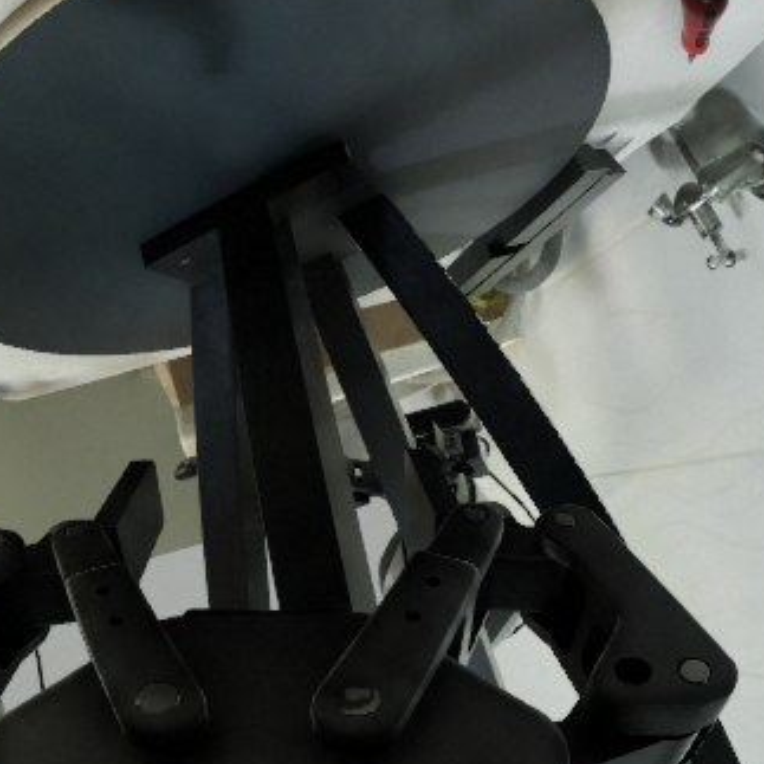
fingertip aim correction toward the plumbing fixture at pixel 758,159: right 36.5 centimeters / up 14.3 centimeters
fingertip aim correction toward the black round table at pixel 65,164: left 8.9 centimeters / up 10.0 centimeters
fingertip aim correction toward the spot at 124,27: left 4.9 centimeters / up 13.8 centimeters
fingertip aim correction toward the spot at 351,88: right 2.8 centimeters / up 13.1 centimeters
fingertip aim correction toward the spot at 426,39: right 5.7 centimeters / up 15.0 centimeters
